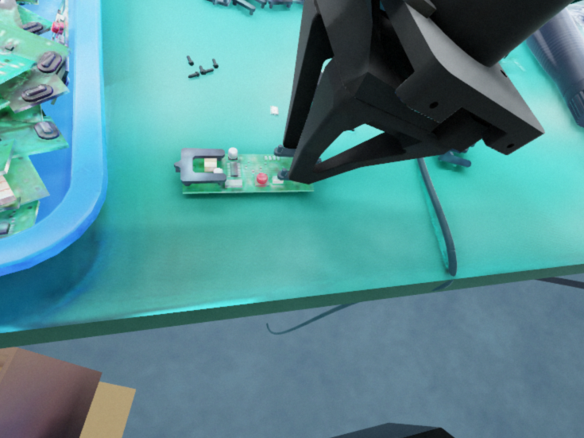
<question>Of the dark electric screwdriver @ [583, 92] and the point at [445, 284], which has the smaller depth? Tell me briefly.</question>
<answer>Going with the point at [445, 284].</answer>
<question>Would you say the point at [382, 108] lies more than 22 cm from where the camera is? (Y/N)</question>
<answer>N.</answer>
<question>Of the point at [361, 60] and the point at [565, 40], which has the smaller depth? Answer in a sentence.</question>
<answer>The closer one is the point at [361, 60].</answer>
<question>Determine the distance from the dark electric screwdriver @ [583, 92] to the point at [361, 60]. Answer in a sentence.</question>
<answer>They're about 30.8 cm apart.</answer>
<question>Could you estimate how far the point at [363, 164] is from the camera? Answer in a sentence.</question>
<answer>That's 16.3 cm.</answer>
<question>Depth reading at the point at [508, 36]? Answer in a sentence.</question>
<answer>The camera is 9.9 cm from the point at [508, 36].</answer>
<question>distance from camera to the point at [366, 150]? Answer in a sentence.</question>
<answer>It's about 15.9 cm away.</answer>
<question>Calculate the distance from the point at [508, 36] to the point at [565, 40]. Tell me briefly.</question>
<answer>Approximately 31.9 cm.</answer>
